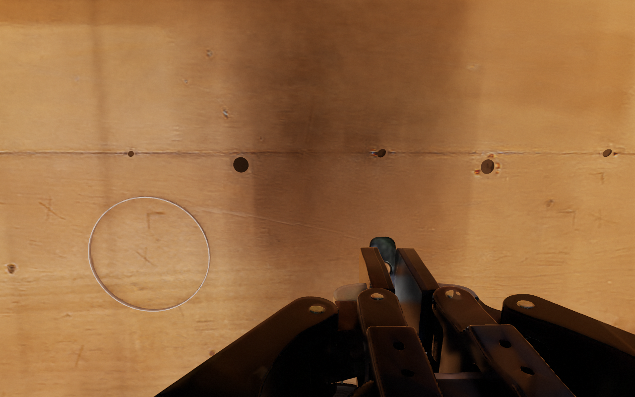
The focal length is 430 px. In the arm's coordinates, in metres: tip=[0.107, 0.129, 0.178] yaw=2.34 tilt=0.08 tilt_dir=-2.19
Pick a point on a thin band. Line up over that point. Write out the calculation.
Thin band: at (140, 309)
Where the gripper would land: (353, 209)
Offset right in the image ≈ -0.142 m
Offset up in the image ≈ -0.068 m
Image right, in the arm's axes = (cos(yaw), sin(yaw)) = (cos(2.34), sin(2.34)) = (-0.696, 0.718)
Image up, in the arm's axes = (-sin(yaw), cos(yaw)) = (-0.718, -0.696)
Move = offset right × image right + offset up × image up = -0.142 × (-0.696, 0.718) + (-0.068) × (-0.718, -0.696) = (0.148, -0.055) m
Goal = tip + move = (0.107, 0.129) + (0.148, -0.055) = (0.255, 0.074) m
Length of the move = √(0.148² + (-0.055)²) = 0.158 m
Lined up already (within 0.02 m)? 0.158 ≥ 0.02, so no
